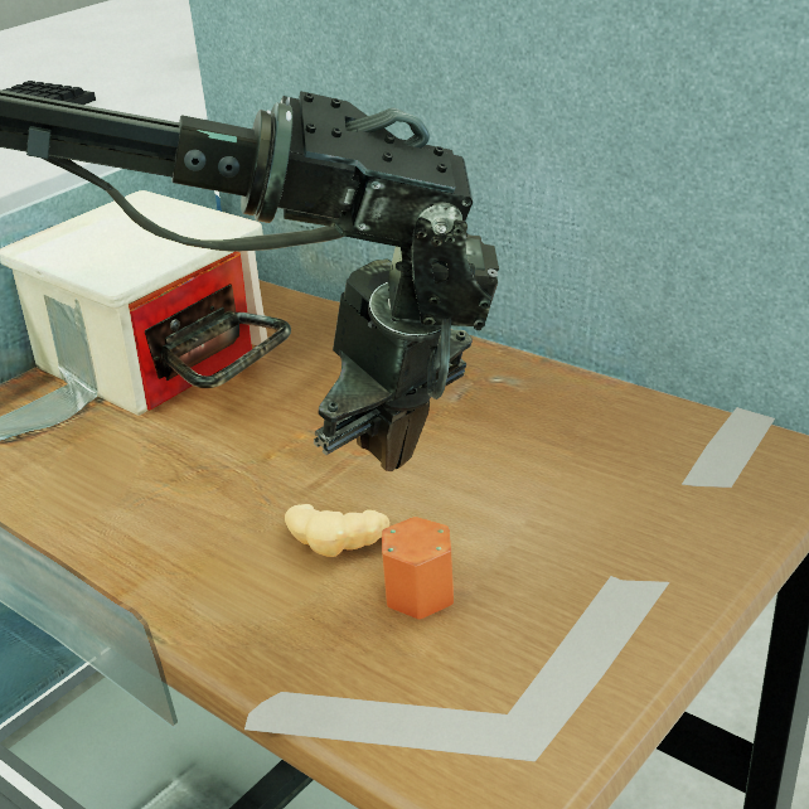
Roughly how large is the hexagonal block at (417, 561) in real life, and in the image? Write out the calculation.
True span ≈ 5.8 cm
Endpoints: (414, 516), (421, 618)
Span in pixels = √((421 - 414)² + (618 - 516)²) = 102 px
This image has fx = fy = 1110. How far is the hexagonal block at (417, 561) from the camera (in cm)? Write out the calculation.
Depth = focal length × true span / span in pixels = 1110 × 5.8 / 102 = 63.1 cm
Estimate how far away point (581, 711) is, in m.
0.558
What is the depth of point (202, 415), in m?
0.840
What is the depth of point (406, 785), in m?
0.529
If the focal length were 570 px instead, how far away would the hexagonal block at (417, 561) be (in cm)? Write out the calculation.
Depth = focal length × true span / span in pixels = 570 × 5.8 / 102 = 32.4 cm
